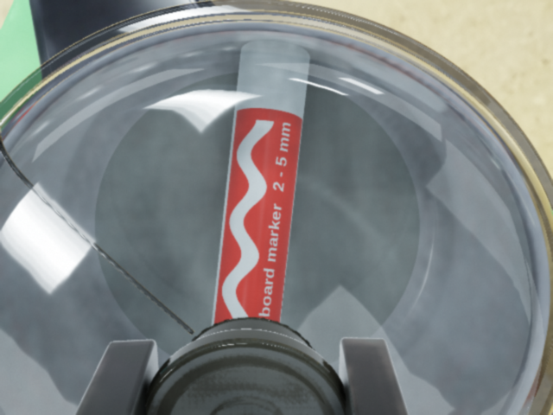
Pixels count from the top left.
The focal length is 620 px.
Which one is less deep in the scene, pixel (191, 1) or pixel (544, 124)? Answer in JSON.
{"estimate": "pixel (191, 1)"}
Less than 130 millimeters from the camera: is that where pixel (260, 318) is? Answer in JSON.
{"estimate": true}
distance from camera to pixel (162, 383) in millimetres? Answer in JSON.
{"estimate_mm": 88}
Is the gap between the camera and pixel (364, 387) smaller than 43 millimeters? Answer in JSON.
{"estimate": false}
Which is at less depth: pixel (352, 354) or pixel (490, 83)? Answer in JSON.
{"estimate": "pixel (352, 354)"}
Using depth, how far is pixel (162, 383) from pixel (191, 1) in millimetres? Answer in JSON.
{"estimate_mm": 67}
